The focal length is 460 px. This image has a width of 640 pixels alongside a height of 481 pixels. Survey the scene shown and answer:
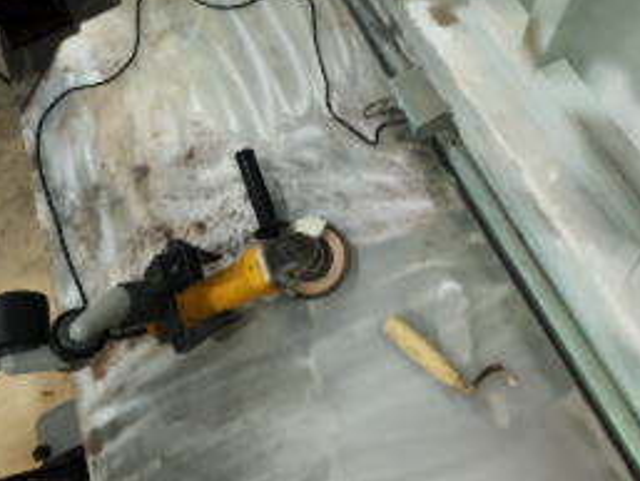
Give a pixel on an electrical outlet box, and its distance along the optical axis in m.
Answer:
(424, 95), 0.670 m

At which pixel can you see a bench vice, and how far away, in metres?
(41,16), 0.941 metres

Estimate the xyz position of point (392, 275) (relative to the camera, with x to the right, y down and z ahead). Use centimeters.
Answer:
(11.3, 4.8, 71.5)

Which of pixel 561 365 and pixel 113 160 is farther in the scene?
pixel 113 160

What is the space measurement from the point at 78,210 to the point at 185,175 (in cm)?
19.9

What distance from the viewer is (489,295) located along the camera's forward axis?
2.239ft

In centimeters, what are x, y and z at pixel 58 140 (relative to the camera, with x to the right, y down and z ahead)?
(-49.1, -19.5, 88.7)

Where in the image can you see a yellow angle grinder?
[262, 270]

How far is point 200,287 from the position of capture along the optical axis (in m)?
0.688

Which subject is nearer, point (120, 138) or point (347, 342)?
point (347, 342)

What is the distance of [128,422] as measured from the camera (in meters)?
0.732

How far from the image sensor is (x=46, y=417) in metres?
1.551

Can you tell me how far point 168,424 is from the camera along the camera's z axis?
72.1 centimetres

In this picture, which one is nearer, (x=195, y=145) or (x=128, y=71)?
(x=195, y=145)

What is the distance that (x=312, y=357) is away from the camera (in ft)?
2.319

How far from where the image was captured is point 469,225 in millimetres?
712

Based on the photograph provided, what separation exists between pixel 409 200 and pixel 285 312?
263 mm

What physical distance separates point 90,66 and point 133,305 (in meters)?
0.604

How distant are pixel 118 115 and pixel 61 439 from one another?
111.8 centimetres

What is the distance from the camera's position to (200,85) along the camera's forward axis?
866 millimetres
